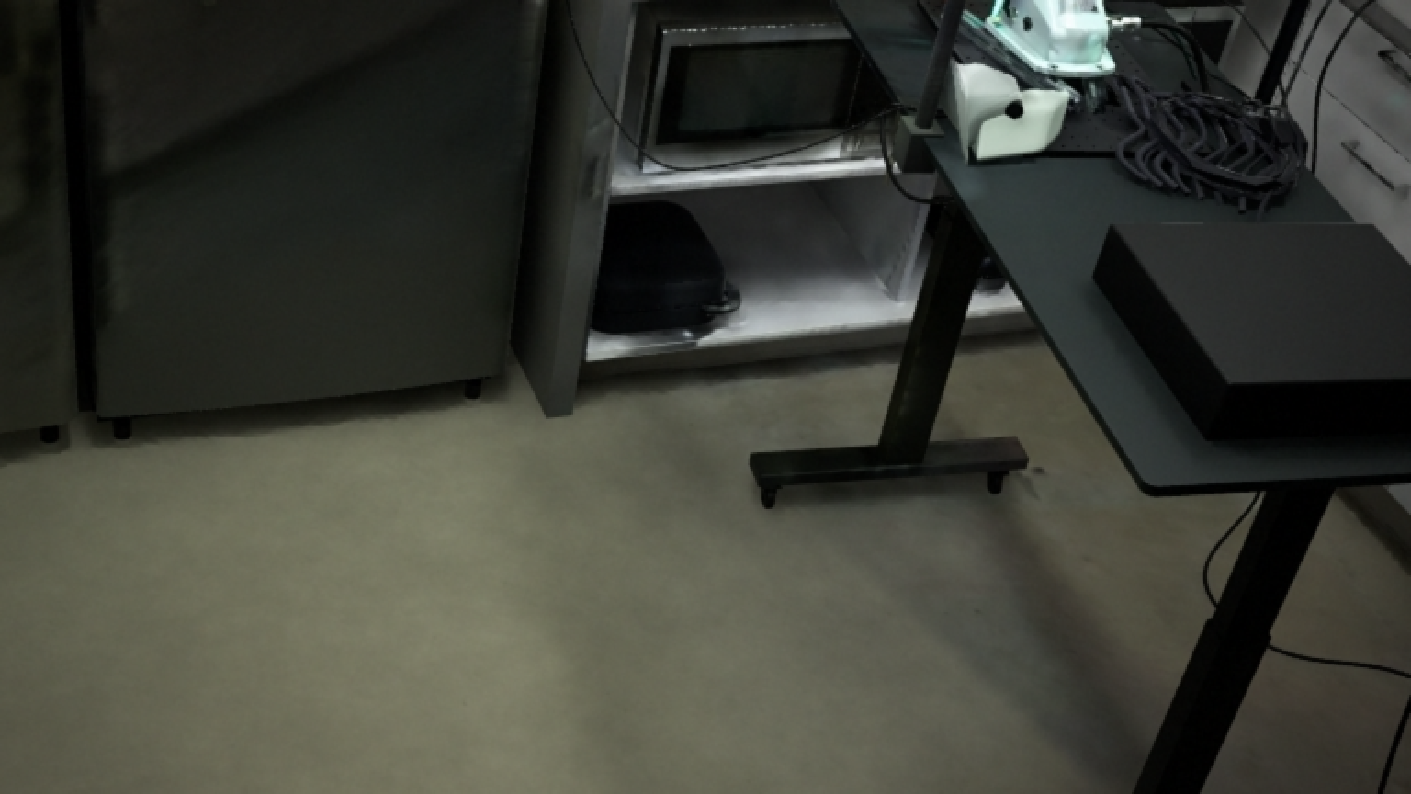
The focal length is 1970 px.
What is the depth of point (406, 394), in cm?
375.5
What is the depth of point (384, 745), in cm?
306.2
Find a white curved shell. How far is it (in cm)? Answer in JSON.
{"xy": [1026, 116], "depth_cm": 278.3}
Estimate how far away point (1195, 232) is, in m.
2.545
